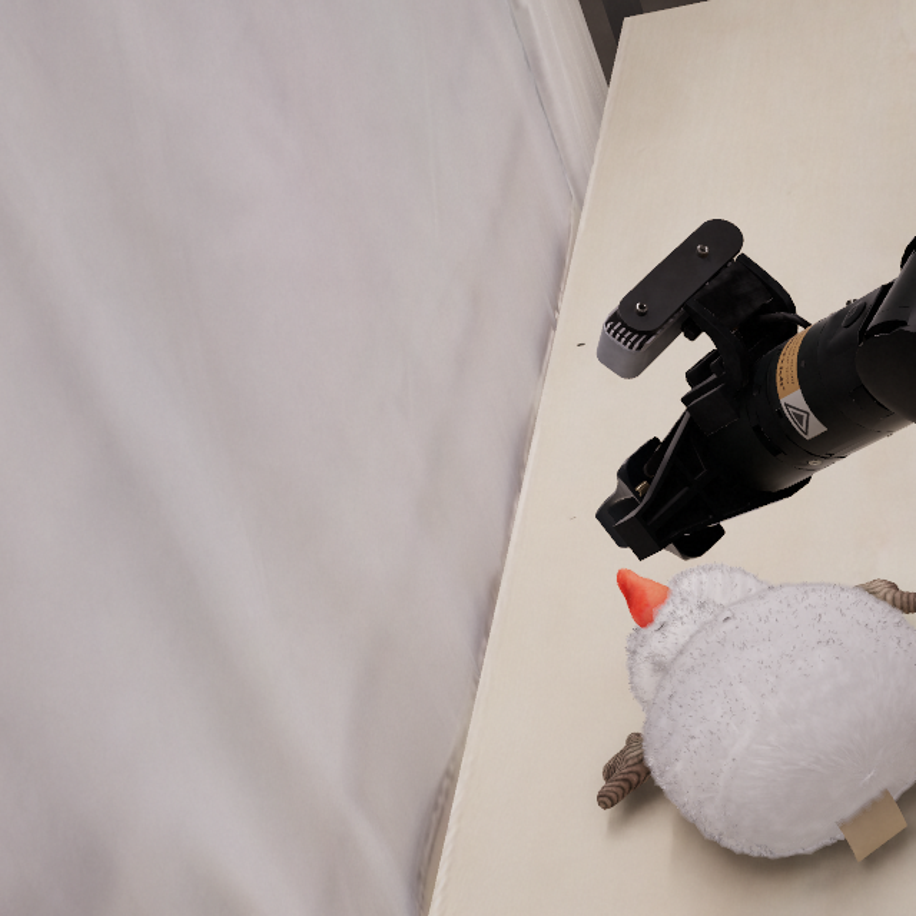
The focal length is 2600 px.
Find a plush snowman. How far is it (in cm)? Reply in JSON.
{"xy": [760, 712], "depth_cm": 134.8}
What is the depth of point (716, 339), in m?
1.128
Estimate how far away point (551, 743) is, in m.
1.542
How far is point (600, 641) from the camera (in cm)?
159.6
